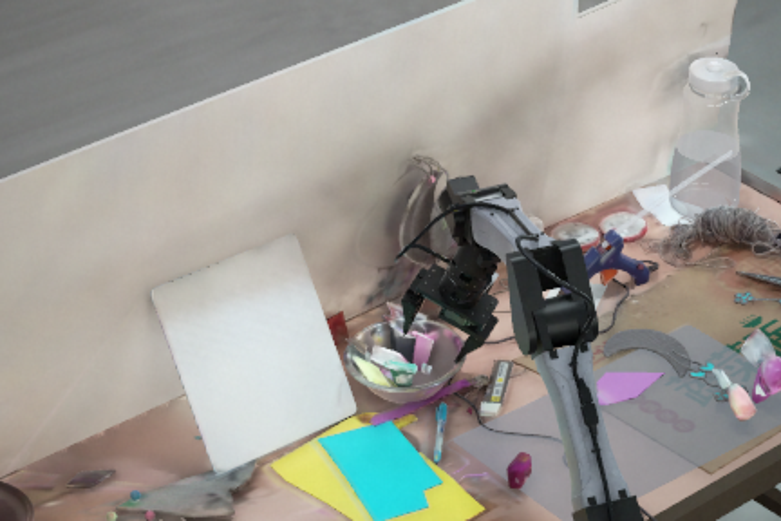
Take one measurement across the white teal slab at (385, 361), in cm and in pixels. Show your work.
Real size ≈ 6.4 cm
Endpoints: (372, 352), (411, 378)
Size in pixels = sqrt((411 - 372)^2 + (378 - 352)^2) = 47 px
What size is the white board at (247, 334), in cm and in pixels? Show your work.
Real size ≈ 25.8 cm
Endpoints: (221, 260), (287, 443)
Size in pixels = sqrt((287 - 221)^2 + (443 - 260)^2) = 195 px
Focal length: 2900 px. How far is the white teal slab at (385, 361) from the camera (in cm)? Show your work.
Distance = focal length * real size / size in pixels = 2900 * 6.4 / 47 = 394.9 cm
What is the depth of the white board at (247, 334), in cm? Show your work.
Distance = focal length * real size / size in pixels = 2900 * 25.8 / 195 = 383.7 cm
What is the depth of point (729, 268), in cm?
419.3
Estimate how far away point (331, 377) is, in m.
3.90
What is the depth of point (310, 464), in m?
3.83
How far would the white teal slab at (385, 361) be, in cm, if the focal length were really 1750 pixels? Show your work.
Distance = focal length * real size / size in pixels = 1750 * 6.4 / 47 = 238.3 cm
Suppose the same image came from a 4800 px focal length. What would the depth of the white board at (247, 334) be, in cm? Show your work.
Distance = focal length * real size / size in pixels = 4800 * 25.8 / 195 = 635.1 cm
